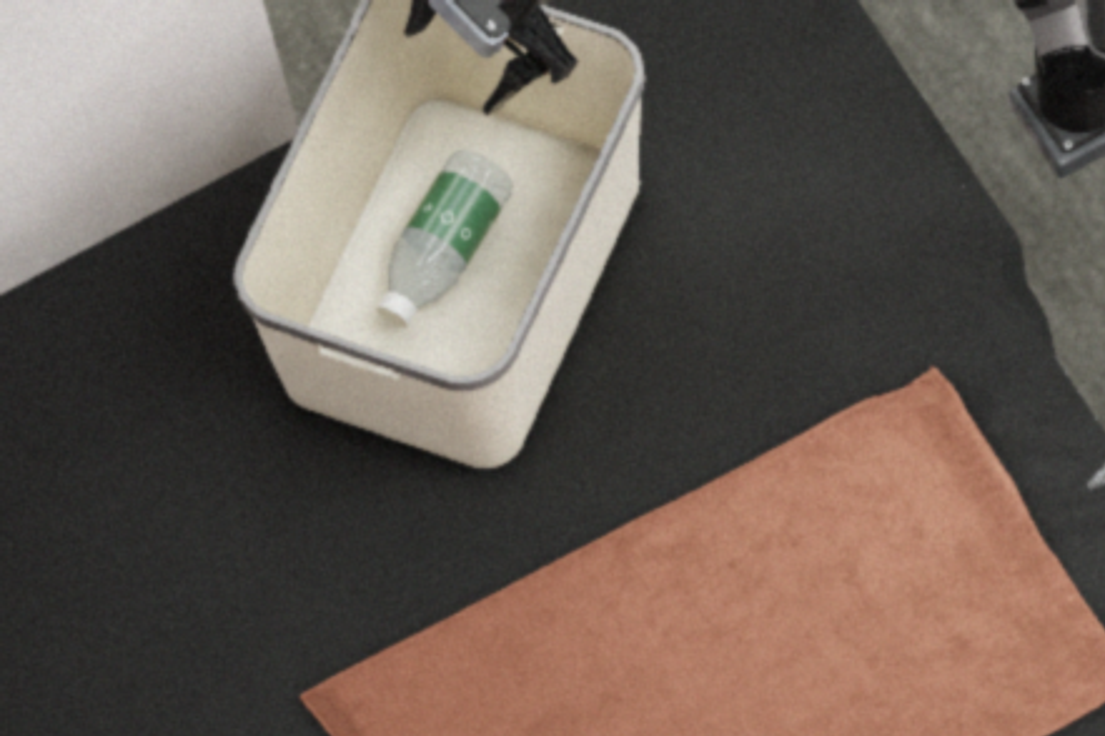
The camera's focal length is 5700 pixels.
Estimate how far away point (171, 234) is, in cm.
491.3
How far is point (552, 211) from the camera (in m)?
4.898
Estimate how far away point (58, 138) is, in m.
4.911
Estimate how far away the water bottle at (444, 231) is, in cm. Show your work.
Actual span ≈ 16.4 cm
Endpoints: (388, 322), (489, 160)
Span in pixels = √((489 − 388)² + (322 − 160)²) = 191 px
Depth = focal length × actual span ÷ span in pixels = 5700 × 16.4 ÷ 191 = 489.4 cm
